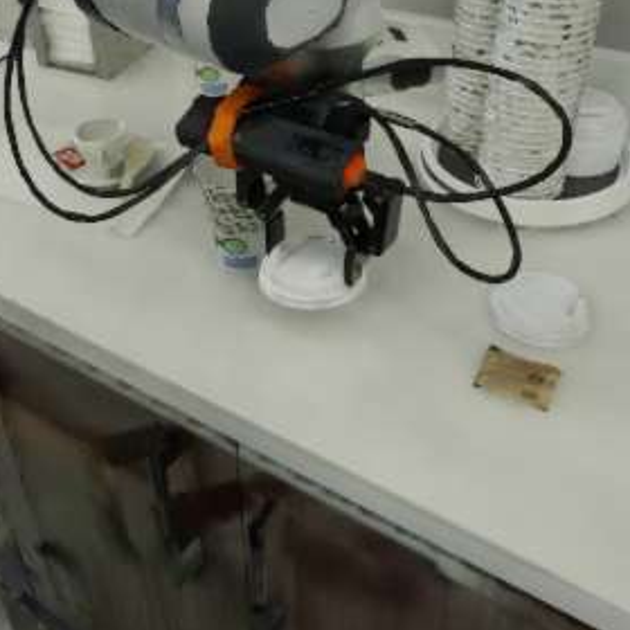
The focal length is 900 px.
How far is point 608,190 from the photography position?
981 mm

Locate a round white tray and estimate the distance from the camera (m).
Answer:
(581, 199), 0.969 m

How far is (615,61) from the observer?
105.7 centimetres

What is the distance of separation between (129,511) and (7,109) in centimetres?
66.2

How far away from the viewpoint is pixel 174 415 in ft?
2.913

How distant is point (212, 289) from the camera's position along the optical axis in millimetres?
909

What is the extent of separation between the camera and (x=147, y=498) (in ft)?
3.433

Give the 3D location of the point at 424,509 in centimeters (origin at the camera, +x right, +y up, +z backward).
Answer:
(7.8, -14.7, -72.4)

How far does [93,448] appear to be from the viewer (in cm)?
105.1

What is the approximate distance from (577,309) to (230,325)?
315 mm

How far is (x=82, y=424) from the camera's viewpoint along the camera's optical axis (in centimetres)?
103.0

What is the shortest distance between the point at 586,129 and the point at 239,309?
1.378ft

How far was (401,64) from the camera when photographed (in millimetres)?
621

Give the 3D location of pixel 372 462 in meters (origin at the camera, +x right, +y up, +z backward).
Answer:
(0.042, -0.117, -0.753)
